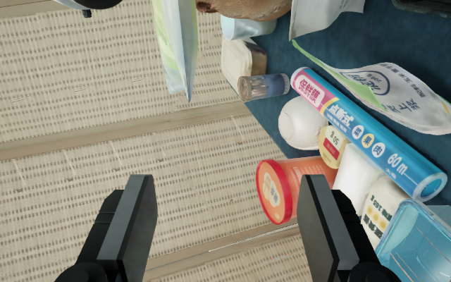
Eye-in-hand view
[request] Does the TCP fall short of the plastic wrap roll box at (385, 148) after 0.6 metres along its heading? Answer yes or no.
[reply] No
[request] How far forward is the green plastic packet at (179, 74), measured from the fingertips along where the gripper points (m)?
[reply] 0.141 metres
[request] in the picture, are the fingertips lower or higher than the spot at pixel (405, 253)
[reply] Higher
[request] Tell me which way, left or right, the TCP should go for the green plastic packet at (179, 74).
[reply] Left
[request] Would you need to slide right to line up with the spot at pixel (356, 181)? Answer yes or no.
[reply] Yes
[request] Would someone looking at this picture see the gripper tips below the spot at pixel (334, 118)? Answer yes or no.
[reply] Yes
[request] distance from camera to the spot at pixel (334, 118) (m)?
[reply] 0.498 metres
